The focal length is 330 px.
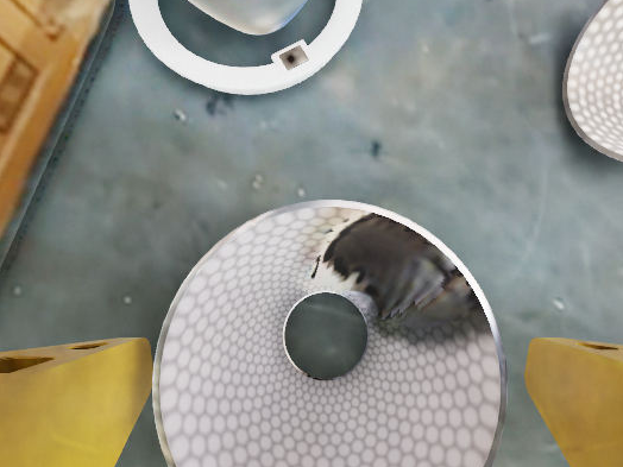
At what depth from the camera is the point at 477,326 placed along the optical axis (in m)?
0.074

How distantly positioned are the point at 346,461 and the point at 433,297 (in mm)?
49

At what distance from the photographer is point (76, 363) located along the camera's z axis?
2.40 inches

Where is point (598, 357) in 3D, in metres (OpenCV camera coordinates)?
(0.054, 0.023, 0.061)

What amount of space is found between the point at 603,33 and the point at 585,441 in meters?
0.139

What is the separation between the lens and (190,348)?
80mm

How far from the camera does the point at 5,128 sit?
10.4cm

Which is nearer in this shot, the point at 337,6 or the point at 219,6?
the point at 219,6

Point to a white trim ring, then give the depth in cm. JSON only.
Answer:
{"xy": [182, 61], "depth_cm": 11.9}

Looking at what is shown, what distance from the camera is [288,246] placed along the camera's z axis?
9.0cm

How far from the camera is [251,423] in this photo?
0.090 meters

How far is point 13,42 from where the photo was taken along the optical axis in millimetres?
98

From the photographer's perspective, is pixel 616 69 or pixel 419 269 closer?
pixel 419 269

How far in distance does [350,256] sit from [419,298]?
2.3 cm

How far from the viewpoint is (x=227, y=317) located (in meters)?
0.091

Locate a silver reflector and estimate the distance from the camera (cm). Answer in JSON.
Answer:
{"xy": [414, 450], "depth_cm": 8.2}

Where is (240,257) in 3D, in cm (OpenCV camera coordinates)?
(-1.7, 0.6, 8.2)

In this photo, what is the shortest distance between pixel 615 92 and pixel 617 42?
0.018 meters

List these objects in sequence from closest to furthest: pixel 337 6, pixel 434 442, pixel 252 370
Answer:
pixel 434 442
pixel 252 370
pixel 337 6
